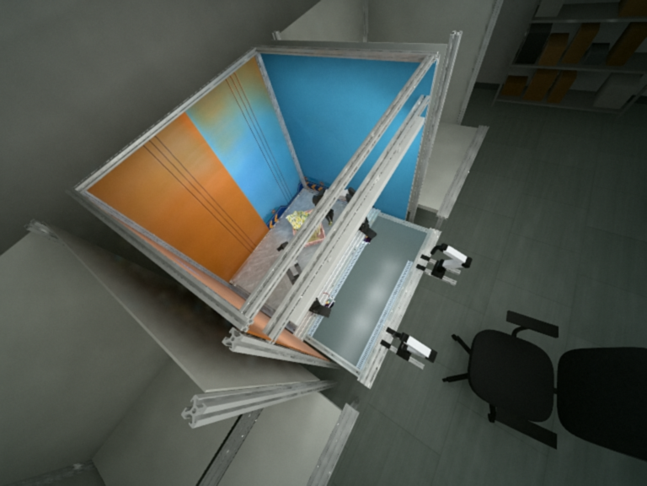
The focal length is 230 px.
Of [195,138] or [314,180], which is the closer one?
[195,138]

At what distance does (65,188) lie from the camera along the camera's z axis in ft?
5.560

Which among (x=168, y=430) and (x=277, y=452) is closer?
(x=277, y=452)

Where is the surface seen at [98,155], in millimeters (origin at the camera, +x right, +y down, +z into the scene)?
(-1763, -685, 1780)

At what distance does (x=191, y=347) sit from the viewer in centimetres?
65.3

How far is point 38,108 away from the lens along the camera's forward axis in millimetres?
1460

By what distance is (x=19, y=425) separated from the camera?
1105 millimetres

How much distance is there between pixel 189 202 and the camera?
1.398m

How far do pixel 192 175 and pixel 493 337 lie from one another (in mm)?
2286

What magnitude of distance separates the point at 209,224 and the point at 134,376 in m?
1.138

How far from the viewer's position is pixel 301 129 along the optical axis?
1725mm

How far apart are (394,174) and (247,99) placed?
1.091 metres

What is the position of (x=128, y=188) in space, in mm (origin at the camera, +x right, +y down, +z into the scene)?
(-960, -268, 1116)

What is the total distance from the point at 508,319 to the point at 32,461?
2855 millimetres

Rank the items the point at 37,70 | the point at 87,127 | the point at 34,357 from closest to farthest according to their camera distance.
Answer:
the point at 34,357, the point at 37,70, the point at 87,127

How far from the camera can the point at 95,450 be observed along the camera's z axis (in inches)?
59.05

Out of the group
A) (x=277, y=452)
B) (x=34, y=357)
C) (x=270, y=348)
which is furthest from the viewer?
(x=277, y=452)

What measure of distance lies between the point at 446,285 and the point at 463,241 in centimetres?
57.5

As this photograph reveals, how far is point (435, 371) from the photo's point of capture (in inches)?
77.99

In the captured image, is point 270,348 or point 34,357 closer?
point 270,348

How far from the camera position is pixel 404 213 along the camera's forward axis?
1.880 meters

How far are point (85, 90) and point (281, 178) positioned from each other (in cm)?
145.9

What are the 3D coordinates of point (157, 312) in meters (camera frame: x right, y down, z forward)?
(-0.545, 0.228, 0.743)
